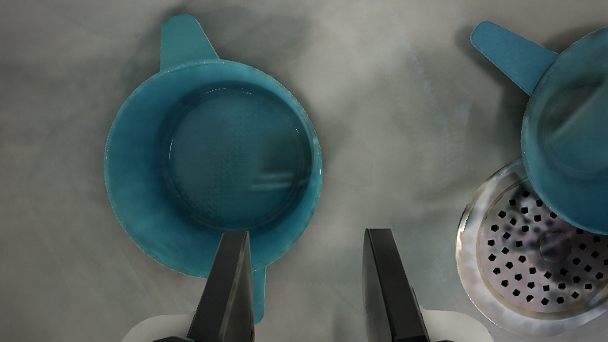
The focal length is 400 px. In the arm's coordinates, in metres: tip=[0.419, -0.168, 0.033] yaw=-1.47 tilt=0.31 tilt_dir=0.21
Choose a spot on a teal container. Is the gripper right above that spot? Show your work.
Teal container: pixel (200, 107)
Spot straight below the gripper: (311, 209)
Error right in the picture ~ -0.062 m
Error up in the picture ~ 0.045 m
Picture right, in the arm's axes = (cos(yaw), sin(yaw)) = (cos(-1.47), sin(-1.47)) = (0.101, -0.995)
Picture up, in the arm's axes = (-sin(yaw), cos(yaw)) = (0.995, 0.101)
Move = error right * picture right + error up * picture up = -0.062 * (0.101, -0.995) + 0.045 * (0.995, 0.101) = (0.039, 0.066) m
New position = tip + move = (0.419, -0.168) + (0.039, 0.066) = (0.458, -0.102) m
Length of the move = sqrt(0.039**2 + 0.066**2) = 0.077 m
Lined up (within 0.02 m)? 0.077 >= 0.02, so no
